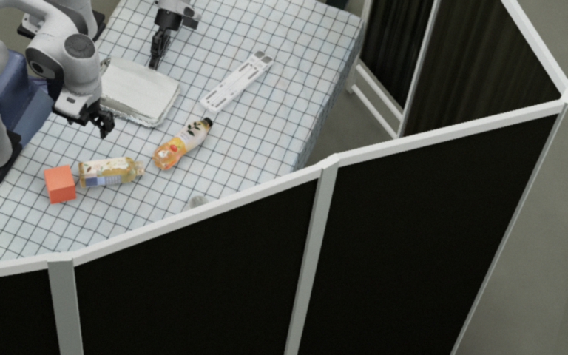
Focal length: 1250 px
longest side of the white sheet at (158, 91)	0.2 m.
